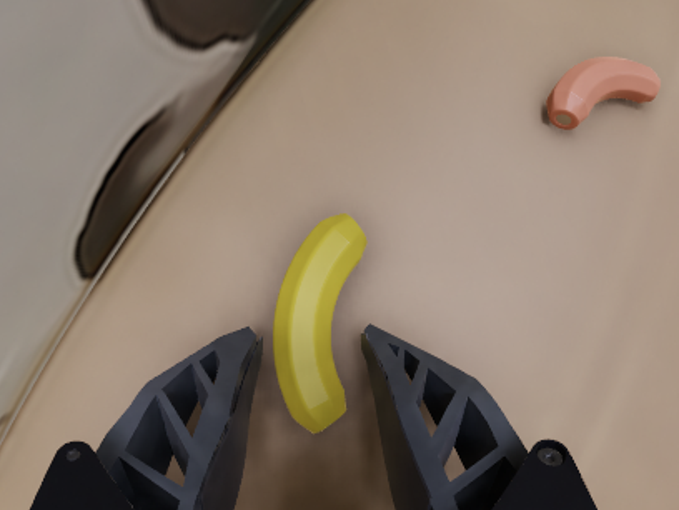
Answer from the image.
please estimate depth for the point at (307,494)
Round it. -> 6 inches
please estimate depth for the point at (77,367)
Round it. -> 6 inches
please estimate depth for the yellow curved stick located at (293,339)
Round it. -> 5 inches
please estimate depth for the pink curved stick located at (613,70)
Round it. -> 7 inches
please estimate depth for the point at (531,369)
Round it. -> 6 inches
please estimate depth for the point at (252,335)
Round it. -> 5 inches
